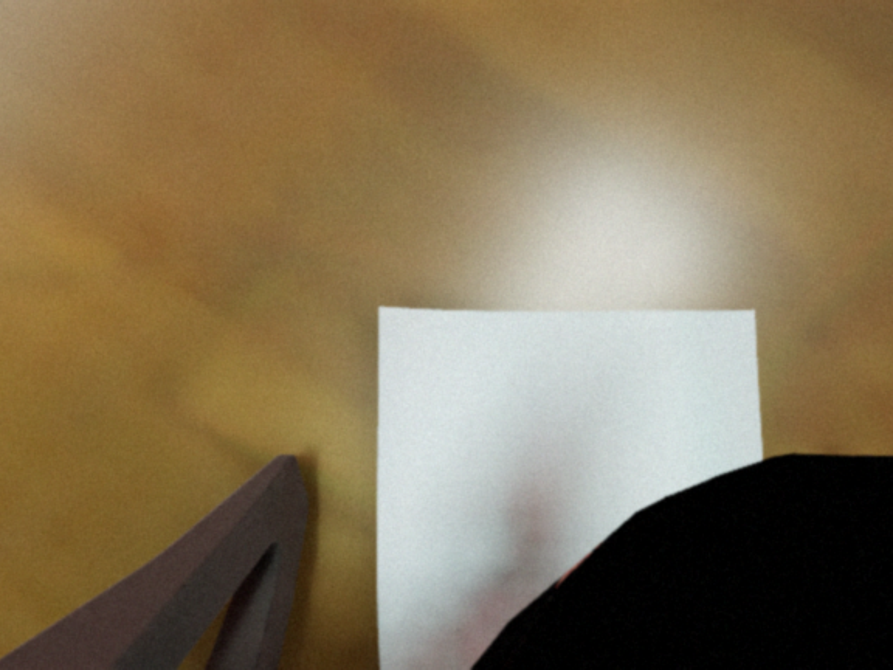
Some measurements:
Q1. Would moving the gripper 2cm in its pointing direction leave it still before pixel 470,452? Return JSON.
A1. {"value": false}

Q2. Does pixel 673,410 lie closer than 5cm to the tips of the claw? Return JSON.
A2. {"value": true}

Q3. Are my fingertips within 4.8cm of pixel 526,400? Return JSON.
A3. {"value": true}

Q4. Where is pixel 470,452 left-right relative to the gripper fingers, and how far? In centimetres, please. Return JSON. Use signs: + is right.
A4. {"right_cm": -2.0}

